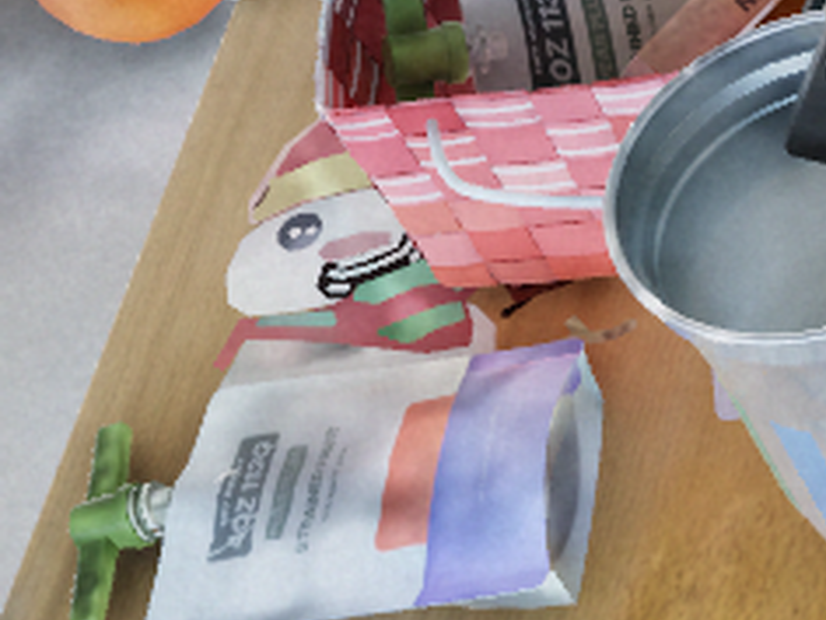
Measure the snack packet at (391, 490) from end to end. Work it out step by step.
True span ≈ 11.8 cm
Edges: (129, 520), (598, 468)
Span in the image = sqrt((598 - 129)^2 + (520 - 468)^2) = 472 px
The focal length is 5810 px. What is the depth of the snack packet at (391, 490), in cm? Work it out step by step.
Distance = focal length * true span / span in the image = 5810 * 11.8 / 472 = 145.2 cm
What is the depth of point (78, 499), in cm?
146.1
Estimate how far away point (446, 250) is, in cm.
144.7
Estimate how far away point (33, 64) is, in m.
2.34
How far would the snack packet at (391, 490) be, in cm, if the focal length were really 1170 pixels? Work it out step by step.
Distance = focal length * true span / span in the image = 1170 * 11.8 / 472 = 29.2 cm
